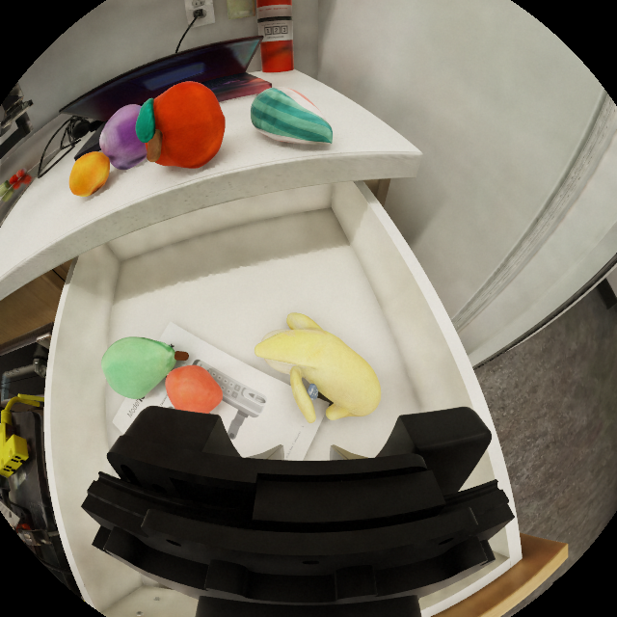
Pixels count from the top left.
hmm, the green toy near (146,369)... left of my hand or right?
left
hmm, the red toy near (195,390)... left of my hand or right?
left
hmm, the pale yellow toy near (326,365)... left of my hand or right?
right
hmm, the surface at (102,442)... left of my hand or right?
left
hmm, the surface at (180,301)... left of my hand or right?
left
hmm, the surface at (120,200)... left of my hand or right?
left
Do you know how far the fingertips are from the green striped toy near (297,124)? Measure in cm. A rough figure will do.
23
I'd like the distance from the camera to the pale yellow toy near (326,365). Measure in cm. A rough figure will do.
21
